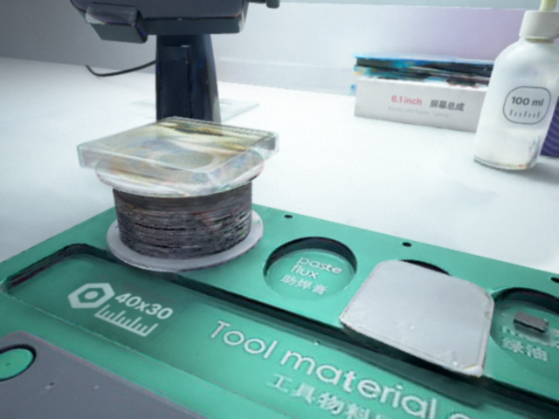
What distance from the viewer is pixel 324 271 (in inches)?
5.42

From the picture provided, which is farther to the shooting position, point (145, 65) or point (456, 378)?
point (145, 65)

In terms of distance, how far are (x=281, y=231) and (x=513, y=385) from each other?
0.085m

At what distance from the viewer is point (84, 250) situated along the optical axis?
141 mm

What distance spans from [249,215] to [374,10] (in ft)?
1.472

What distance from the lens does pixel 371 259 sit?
13.7cm

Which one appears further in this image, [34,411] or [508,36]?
[508,36]

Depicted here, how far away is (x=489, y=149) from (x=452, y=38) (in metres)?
0.244

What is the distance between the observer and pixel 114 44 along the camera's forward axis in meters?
0.683

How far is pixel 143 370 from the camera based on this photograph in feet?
0.300

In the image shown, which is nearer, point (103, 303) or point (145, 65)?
point (103, 303)

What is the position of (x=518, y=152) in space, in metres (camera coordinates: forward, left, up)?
(0.284, -0.166, 0.040)

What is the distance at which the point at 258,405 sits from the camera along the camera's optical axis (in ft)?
0.277

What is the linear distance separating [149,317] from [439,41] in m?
0.488

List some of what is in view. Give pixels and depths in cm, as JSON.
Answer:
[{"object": "clear square box", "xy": [143, 154], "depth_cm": 12.1}, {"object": "white needle bottle", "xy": [536, 78], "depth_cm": 26.4}, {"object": "light grey square plate", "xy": [379, 307], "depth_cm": 11.2}, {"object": "blue flat packet", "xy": [380, 57], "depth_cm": 41.9}, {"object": "white cardboard box", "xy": [399, 99], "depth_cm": 40.6}, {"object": "dark grey solder spool", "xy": [150, 229], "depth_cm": 12.5}]

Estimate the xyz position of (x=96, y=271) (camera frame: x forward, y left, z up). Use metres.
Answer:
(0.132, 0.059, -0.020)

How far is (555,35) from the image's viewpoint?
26.2cm

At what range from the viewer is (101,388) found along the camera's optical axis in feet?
0.271
